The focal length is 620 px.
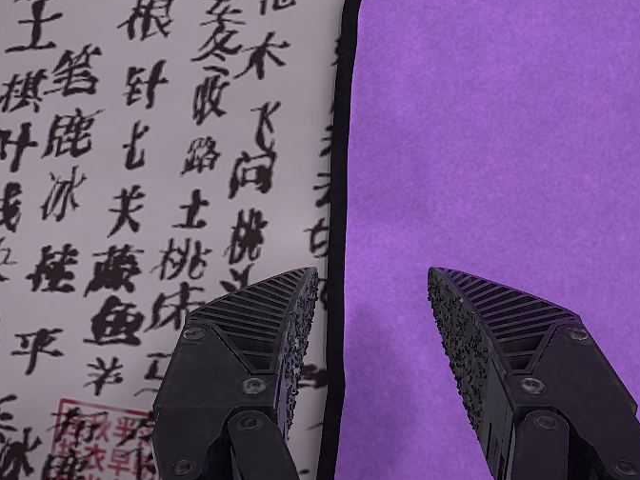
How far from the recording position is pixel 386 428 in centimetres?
23.7

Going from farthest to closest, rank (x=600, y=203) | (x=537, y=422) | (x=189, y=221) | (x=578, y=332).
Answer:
(x=189, y=221), (x=600, y=203), (x=578, y=332), (x=537, y=422)

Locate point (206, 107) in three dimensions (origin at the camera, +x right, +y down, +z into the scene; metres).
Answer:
(-0.048, -0.056, 0.264)

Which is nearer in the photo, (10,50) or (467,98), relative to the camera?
(467,98)

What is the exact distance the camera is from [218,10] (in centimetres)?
26.7

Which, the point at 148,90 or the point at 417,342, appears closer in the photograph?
the point at 417,342

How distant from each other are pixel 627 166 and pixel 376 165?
0.096 metres

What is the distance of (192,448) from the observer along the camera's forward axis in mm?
112

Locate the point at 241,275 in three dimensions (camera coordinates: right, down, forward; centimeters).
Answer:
(-3.2, 1.5, 25.5)

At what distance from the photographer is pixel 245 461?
0.357 ft

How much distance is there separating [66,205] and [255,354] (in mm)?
165

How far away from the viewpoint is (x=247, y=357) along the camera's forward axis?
139 mm

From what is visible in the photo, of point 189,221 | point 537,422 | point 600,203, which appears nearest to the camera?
point 537,422

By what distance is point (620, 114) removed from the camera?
0.778 ft

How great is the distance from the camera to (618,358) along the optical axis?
229 mm

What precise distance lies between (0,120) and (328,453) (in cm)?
20.0

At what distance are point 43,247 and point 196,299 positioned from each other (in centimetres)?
7.1

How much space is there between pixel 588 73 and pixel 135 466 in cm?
23.7

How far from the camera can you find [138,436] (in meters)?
0.254

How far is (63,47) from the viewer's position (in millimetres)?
275

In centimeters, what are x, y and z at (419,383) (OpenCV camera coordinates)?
(3.8, 5.5, 23.7)

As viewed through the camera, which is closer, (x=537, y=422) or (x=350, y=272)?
(x=537, y=422)

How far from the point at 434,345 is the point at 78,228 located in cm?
15.6
